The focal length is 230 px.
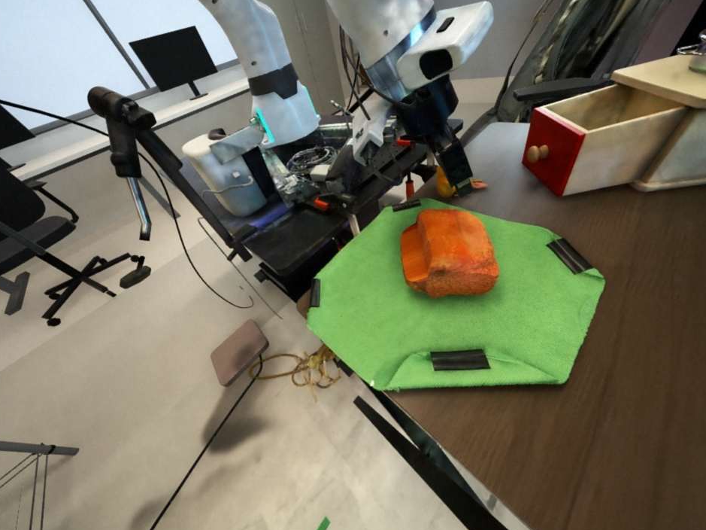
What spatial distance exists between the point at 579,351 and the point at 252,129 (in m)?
0.567

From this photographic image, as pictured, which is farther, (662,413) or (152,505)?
(152,505)

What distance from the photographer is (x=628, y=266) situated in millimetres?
258

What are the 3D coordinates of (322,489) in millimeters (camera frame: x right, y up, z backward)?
(-97, -695, -721)

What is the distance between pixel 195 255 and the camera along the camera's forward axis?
173.4 centimetres

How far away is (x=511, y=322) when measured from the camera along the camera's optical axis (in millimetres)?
242

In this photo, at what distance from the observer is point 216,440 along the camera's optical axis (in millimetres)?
871

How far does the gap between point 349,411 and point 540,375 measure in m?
0.802

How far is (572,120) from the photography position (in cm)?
36.6

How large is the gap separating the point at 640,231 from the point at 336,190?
0.420 m

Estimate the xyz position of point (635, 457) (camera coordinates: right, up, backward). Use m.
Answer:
(0.198, -0.135, -0.167)

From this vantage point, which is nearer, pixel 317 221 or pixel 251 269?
pixel 317 221

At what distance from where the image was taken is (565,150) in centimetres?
31.2

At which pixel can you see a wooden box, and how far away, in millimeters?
[580,144], 291 millimeters

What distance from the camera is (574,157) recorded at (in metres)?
0.303

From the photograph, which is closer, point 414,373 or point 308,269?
point 414,373

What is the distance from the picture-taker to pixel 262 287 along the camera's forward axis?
1361mm

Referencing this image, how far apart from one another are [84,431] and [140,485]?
0.450m
